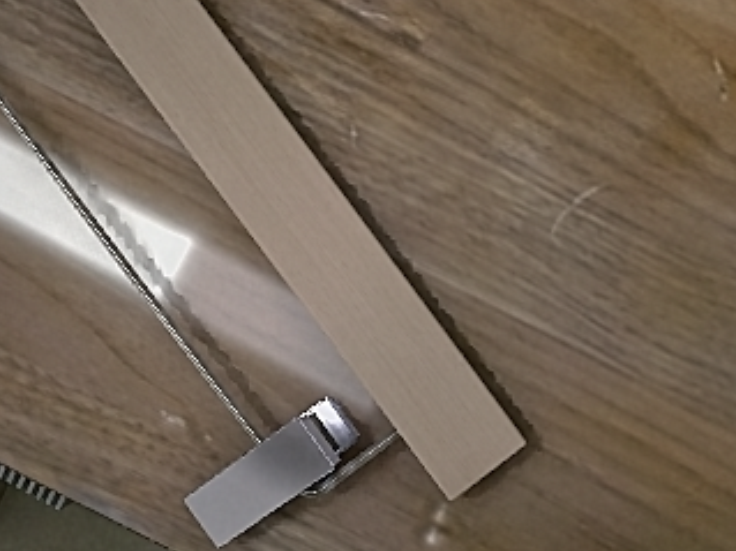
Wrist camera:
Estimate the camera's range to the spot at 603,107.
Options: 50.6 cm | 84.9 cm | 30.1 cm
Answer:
30.1 cm
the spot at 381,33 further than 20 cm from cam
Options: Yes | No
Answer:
Yes
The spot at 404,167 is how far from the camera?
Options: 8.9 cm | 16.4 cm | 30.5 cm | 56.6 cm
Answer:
30.5 cm
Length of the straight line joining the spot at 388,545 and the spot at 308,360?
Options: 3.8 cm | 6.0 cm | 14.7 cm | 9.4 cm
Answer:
6.0 cm
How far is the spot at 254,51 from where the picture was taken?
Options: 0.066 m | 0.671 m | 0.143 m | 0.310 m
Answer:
0.310 m
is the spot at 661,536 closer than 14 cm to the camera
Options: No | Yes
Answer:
No
